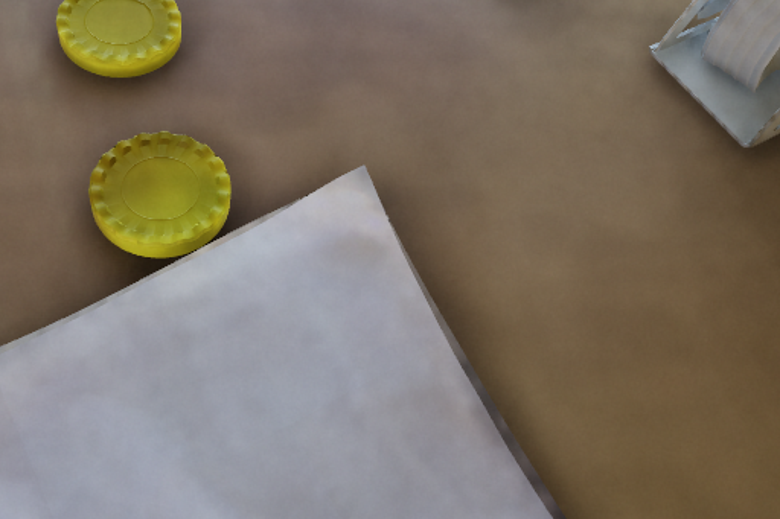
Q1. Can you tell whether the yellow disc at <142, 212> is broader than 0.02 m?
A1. Yes

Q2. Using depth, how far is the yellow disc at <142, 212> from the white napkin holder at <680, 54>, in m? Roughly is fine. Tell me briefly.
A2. Around 0.16 m.

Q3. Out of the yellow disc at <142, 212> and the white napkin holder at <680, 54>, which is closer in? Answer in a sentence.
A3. It looks like the yellow disc is nearer.

